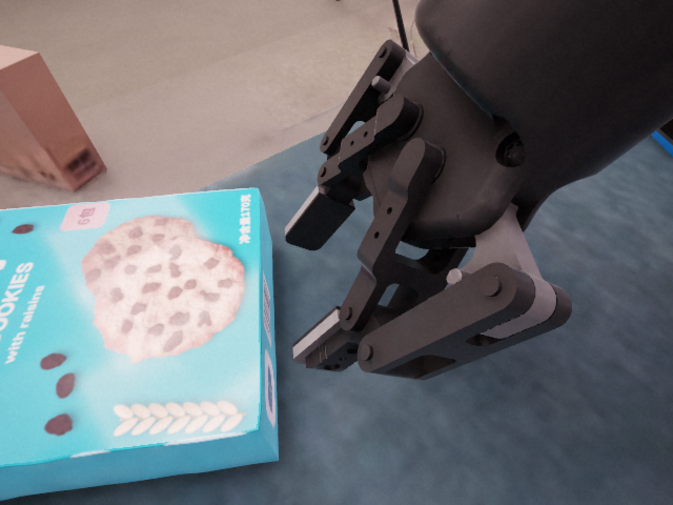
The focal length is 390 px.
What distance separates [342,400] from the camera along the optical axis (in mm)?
199

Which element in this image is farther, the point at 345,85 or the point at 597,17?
the point at 345,85

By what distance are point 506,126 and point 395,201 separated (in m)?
0.04

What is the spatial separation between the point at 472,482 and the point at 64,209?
0.812 ft

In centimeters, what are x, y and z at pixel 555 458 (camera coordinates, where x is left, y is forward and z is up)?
(-10.2, 18.2, -9.6)

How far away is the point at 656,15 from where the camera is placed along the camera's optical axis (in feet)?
0.25

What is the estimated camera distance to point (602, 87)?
85 millimetres

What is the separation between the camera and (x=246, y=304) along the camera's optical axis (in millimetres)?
175

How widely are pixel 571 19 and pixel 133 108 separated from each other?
6.348ft

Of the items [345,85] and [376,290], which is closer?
[376,290]

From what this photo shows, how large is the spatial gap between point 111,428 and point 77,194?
147.9cm

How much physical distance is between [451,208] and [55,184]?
1.61 m

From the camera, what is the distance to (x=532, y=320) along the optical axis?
0.10 meters

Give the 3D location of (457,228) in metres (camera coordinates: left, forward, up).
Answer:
(-0.035, 0.112, 0.007)

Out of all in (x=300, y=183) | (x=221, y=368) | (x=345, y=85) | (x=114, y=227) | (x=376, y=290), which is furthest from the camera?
(x=345, y=85)

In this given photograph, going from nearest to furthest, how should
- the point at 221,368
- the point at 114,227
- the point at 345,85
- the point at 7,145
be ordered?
the point at 221,368, the point at 114,227, the point at 7,145, the point at 345,85

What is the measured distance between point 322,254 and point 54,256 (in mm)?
145

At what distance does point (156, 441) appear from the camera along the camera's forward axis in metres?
0.14

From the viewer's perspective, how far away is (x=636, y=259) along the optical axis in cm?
25.4

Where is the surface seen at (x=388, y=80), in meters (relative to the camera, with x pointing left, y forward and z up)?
(-0.023, 0.174, 0.076)

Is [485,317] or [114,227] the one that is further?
[114,227]

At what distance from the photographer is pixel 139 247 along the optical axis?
0.20m

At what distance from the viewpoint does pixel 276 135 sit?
155.6 cm
